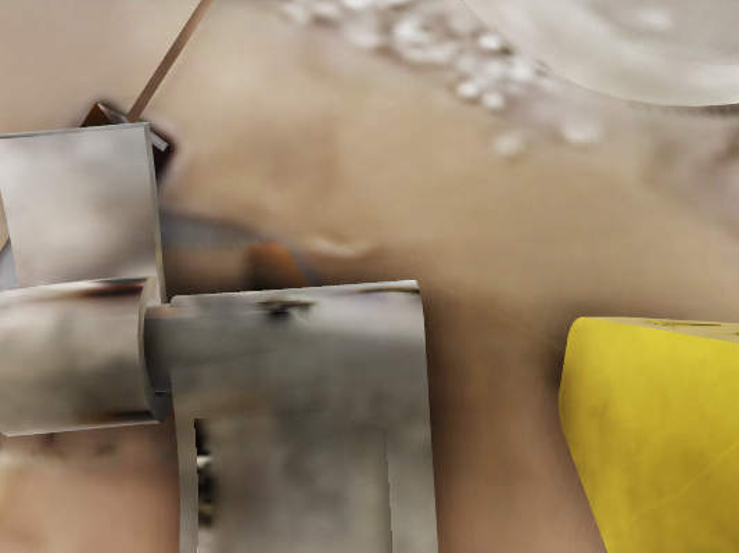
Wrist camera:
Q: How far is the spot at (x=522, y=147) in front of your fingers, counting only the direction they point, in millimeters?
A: Roughly 21 mm ahead of the tips.
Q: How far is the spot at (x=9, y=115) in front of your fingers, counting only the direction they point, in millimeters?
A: Roughly 23 mm ahead of the tips.
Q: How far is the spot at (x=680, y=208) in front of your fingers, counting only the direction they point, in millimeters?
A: Roughly 17 mm ahead of the tips.
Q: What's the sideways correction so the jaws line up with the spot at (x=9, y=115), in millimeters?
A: Approximately 36 mm to the left.
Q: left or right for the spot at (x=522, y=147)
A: Looks like right.
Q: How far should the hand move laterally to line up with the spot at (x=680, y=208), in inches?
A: It's 2.3 in to the right.
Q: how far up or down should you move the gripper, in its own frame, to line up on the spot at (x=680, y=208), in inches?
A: Move 0.6 in up.
